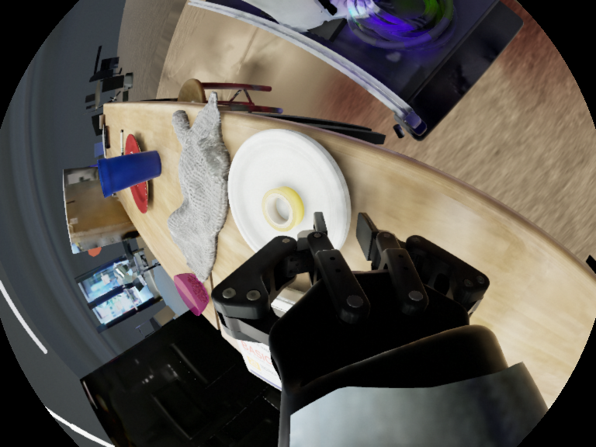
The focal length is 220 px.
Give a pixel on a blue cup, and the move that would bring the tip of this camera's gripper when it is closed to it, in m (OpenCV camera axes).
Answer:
(136,168), offset (-0.381, -0.117, 0.193)

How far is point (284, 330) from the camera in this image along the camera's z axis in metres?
0.066

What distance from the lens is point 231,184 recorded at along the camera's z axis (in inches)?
9.63

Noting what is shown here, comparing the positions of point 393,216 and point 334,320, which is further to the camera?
point 393,216

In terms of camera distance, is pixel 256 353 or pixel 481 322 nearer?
pixel 481 322

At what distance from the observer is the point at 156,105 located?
36.8 cm

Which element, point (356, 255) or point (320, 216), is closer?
point (320, 216)

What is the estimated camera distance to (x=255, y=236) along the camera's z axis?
0.852 feet

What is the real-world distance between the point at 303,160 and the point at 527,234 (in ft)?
0.702

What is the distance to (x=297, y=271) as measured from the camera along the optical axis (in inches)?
4.69

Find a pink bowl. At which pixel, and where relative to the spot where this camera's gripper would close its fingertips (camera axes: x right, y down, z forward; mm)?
(188, 293), offset (-337, 196, 358)

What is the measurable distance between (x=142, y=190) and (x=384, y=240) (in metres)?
0.725

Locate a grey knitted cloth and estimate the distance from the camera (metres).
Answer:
(210, 169), 0.254 metres

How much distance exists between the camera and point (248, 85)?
3.352 feet

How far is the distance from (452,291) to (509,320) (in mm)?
153

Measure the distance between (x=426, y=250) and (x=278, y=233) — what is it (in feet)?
0.554

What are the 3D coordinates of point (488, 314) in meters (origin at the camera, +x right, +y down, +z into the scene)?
(0.187, 0.089, 0.139)

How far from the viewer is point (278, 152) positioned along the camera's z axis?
20.5 centimetres

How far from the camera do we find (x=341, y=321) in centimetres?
6.9

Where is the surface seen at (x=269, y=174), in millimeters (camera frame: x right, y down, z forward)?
(-30, -52, 223)

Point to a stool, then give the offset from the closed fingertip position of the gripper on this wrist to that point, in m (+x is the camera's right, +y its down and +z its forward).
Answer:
(194, 86), offset (-0.498, -0.614, 0.584)
